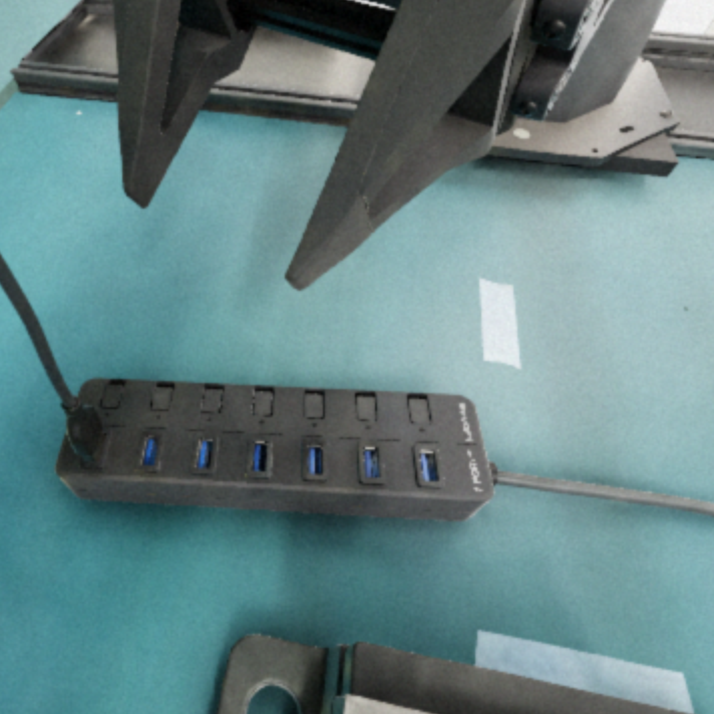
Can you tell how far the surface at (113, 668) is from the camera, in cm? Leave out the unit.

13.2

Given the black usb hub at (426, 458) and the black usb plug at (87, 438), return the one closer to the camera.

black usb plug

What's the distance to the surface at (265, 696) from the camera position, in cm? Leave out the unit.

14.0

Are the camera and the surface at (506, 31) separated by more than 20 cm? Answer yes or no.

no

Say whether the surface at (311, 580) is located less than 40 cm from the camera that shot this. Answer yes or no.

yes

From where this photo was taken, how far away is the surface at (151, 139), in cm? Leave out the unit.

15.7

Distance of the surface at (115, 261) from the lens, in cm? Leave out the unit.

25.1

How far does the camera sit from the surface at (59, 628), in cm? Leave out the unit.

13.5

